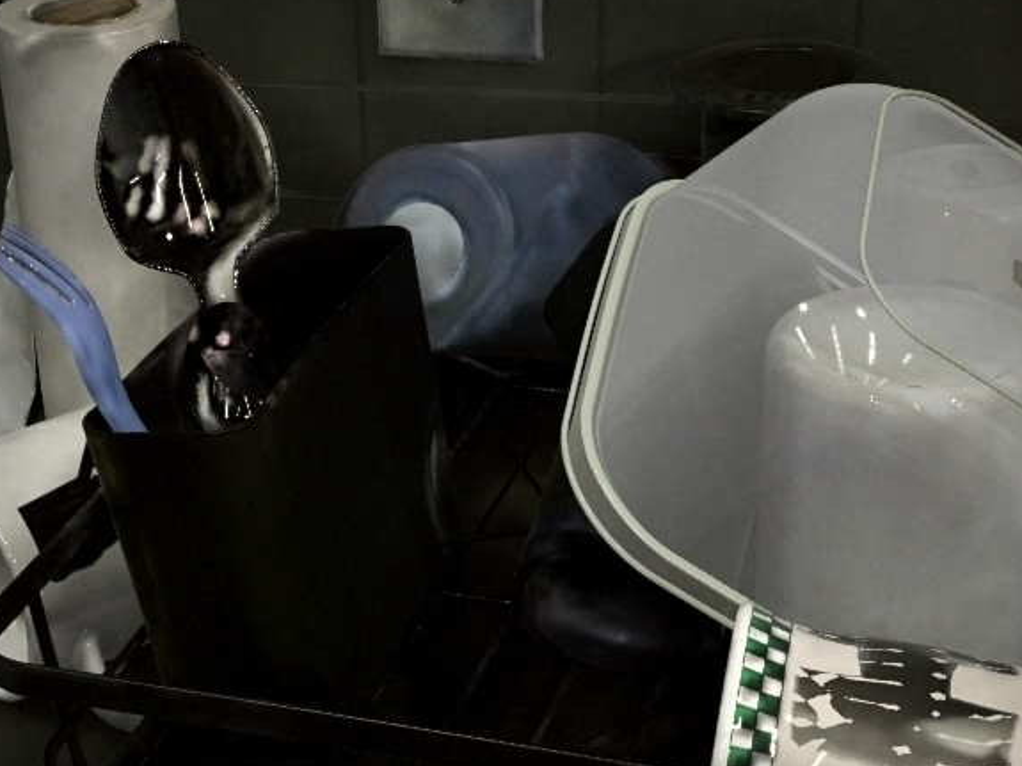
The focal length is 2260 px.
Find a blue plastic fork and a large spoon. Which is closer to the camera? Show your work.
Blue plastic fork: at (98, 365), depth ≈ 61.2 cm
Large spoon: at (178, 196), depth ≈ 71.7 cm
Comparison: 61.2 < 71.7
Closer to the camera: blue plastic fork
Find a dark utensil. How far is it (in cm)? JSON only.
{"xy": [210, 335], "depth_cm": 68.5}
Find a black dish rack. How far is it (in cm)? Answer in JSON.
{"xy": [84, 523], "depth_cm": 64.1}
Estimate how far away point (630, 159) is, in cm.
85.5
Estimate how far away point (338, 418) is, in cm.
66.6
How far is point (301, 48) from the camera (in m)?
0.907
